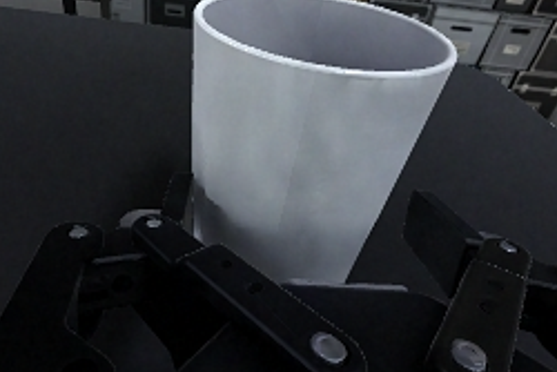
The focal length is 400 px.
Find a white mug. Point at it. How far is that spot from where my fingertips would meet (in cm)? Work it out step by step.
Where the fingertips would meet: at (296, 189), depth ≈ 17.0 cm
White mug: at (288, 79), depth ≈ 10.0 cm
Forward = object depth − fingertip depth = 10.0 − 17.0 = -7.0 cm
Right of the fingertips ≈ -1.2 cm
Down from the fingertips ≈ -3.7 cm
Straight-line distance = √(forward² + right² + down²) = √((-7.0)² + (-1.2)² + (-3.7)²) = 8.0 cm
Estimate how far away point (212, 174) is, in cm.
13.4
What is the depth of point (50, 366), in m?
0.065
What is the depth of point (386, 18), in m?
0.155
